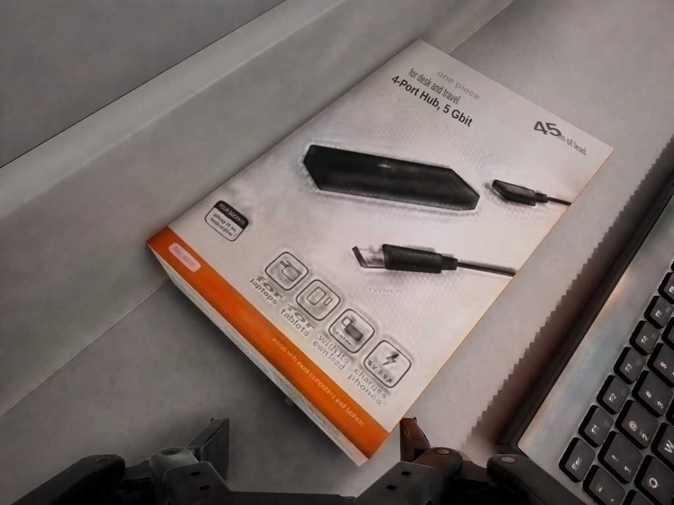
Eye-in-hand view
(1) How far does the camera sit from the point at (415,47), in centimeters? Number only.
Solution: 25.7
(2) Could you figure out which of the point at (17,221) and the point at (129,363) is farther away?
Solution: point at (129,363)
(3) Out of the point at (103,160) and the point at (460,411), which is closer in?
Solution: point at (103,160)
(4) How far does the camera sit from the point at (521,311), in centimeters? Number only.
Solution: 24.2
